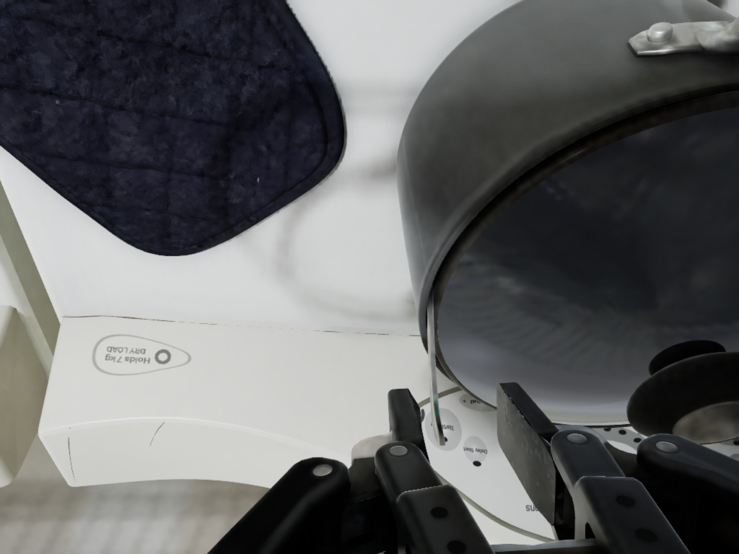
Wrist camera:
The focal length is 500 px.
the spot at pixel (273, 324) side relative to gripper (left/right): left
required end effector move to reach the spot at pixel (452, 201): right 4mm; up 69mm; forward 29mm
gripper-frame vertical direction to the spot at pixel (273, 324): down
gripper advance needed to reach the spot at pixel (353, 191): 156mm
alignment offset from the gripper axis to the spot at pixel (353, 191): left 32mm; up 72mm
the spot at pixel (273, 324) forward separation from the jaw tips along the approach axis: 228mm
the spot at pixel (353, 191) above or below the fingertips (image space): above
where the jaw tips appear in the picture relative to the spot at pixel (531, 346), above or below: below
